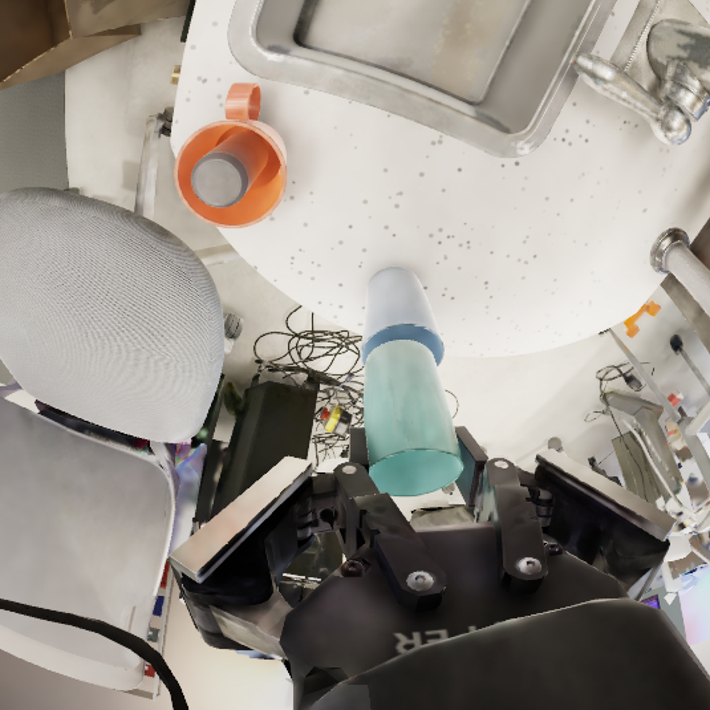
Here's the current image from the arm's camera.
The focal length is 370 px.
Query: distance camera the surface at (126, 60)
Roughly is fine.
Result: 48 centimeters.
Query: distance camera the chair seen at (143, 309)
Roughly is fine.
Result: 38 centimeters.
Query: distance camera the teal cup seen at (424, 466)
Roughly is fine.
Result: 17 centimeters.
Query: distance camera the tap lever seen at (662, 114)
Roughly is fine.
Result: 11 centimeters.
Query: distance camera the surface at (382, 566)
Roughly is fine.
Result: 7 centimeters.
Query: distance camera the surface at (442, 13)
Roughly is fine.
Result: 17 centimeters.
